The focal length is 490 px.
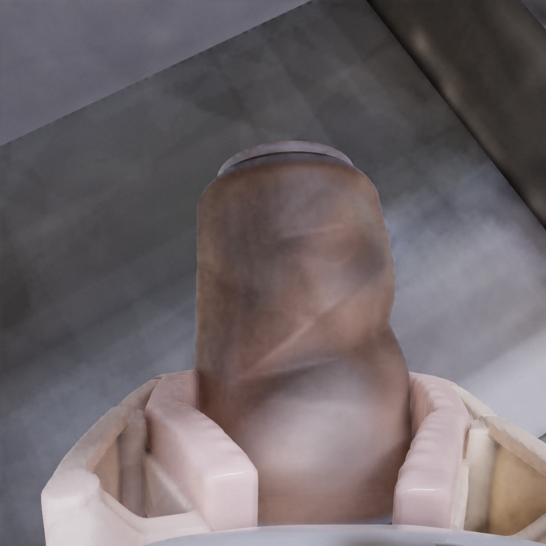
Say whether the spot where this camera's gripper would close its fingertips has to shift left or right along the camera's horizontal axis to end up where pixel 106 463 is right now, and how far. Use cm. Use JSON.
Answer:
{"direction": "left", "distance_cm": 4.5}

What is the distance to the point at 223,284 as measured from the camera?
0.157 m

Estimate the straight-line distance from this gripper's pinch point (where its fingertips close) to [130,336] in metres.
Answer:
0.211

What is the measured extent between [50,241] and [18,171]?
0.068m

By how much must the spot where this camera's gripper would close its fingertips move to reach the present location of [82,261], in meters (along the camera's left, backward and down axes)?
(0.152, -0.195, -0.053)

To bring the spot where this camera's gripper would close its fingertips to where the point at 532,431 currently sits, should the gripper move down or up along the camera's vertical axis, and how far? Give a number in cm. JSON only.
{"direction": "down", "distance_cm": 6.3}

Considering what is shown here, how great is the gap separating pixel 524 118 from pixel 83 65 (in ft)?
1.015

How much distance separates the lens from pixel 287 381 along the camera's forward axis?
0.440ft

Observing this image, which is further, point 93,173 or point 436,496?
point 93,173

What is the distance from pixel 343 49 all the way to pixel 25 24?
0.351 metres

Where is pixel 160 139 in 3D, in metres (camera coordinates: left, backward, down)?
(0.092, -0.395, -0.108)

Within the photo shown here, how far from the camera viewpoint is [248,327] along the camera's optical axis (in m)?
0.146

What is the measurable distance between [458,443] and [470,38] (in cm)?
33.9

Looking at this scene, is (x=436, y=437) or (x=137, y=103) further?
(x=137, y=103)

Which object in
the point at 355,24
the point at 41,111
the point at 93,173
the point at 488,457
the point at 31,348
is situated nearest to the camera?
the point at 488,457

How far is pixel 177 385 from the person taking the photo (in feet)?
0.419

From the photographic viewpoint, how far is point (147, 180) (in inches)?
15.14

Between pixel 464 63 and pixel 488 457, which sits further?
pixel 464 63

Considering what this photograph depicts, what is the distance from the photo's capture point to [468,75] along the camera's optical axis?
369 mm

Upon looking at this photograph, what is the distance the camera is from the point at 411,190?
0.381 m

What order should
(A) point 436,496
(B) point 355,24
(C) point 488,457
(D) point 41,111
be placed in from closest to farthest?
1. (A) point 436,496
2. (C) point 488,457
3. (D) point 41,111
4. (B) point 355,24

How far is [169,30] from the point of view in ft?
0.464

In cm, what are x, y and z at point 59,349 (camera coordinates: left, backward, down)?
(15.2, -34.7, 5.5)

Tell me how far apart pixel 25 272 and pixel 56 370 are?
7.9cm

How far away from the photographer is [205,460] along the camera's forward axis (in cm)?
8.6

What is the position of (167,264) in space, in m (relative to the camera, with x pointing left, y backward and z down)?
(0.079, -0.365, -0.007)

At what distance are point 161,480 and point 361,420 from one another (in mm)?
56
